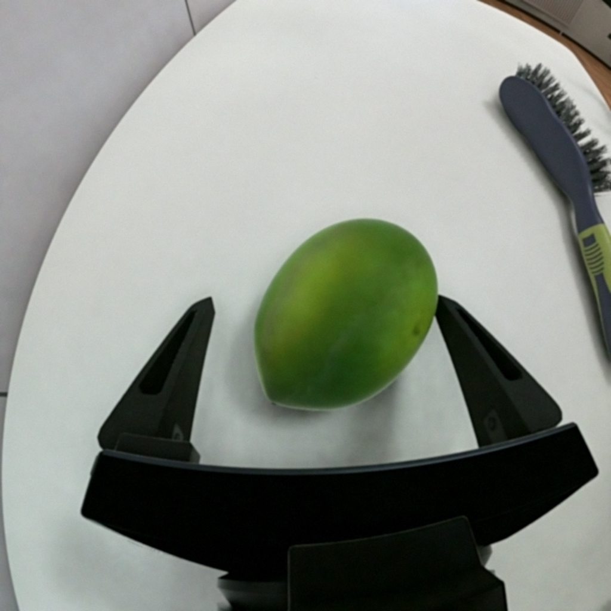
the point at x=317, y=522 z-depth (cm) = 4.0
farther target (the brush at pixel x=555, y=156, the green lime at pixel x=338, y=350) = brush
the point at x=89, y=137 depth from viewpoint (cm) = 17.3
Euclidean the green lime at pixel x=338, y=350–the brush at pixel x=555, y=156 (cm) = 24.4
